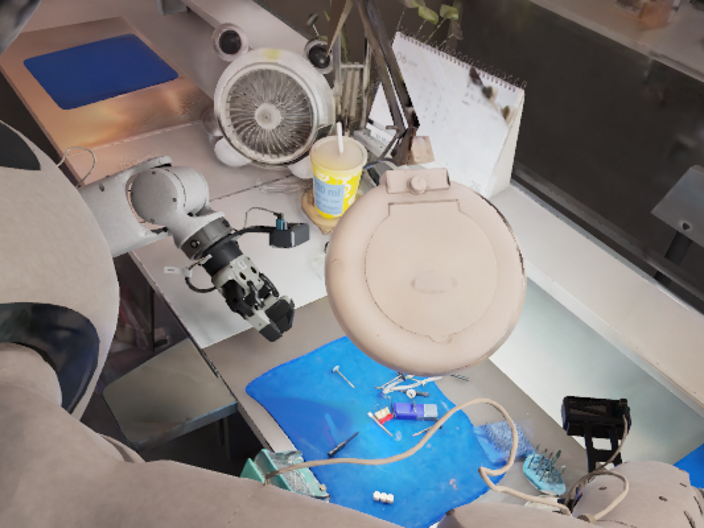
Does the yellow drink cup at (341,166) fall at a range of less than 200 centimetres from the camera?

Yep

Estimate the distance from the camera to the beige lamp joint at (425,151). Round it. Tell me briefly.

Roughly 80 centimetres.

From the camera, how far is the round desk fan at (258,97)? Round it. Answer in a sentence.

That's 129 centimetres.

